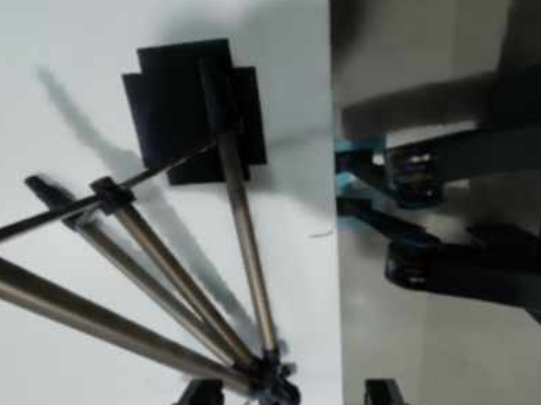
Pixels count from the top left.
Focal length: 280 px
- further back: the point at [515, 389] or the point at [65, 2]: point at [515, 389]
- camera distance difference the point at [58, 239] vs the point at [324, 32] (m): 0.147
- the point at [414, 267] camera range (m): 0.505
- shallower of the point at [289, 387] and the point at [20, 394]: point at [289, 387]
- the point at [289, 387] / the point at [20, 394] distance (m): 0.494
